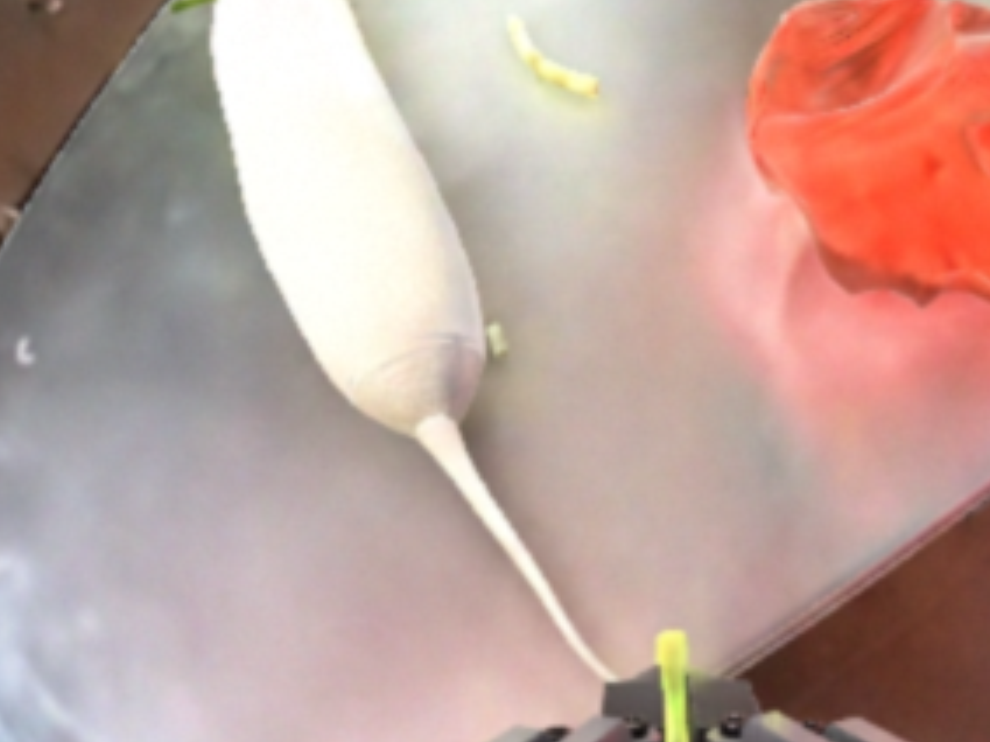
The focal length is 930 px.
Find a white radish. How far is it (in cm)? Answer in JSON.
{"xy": [330, 201], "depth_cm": 27.0}
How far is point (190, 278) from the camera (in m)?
0.342
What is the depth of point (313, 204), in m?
0.270
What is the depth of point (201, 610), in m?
0.290
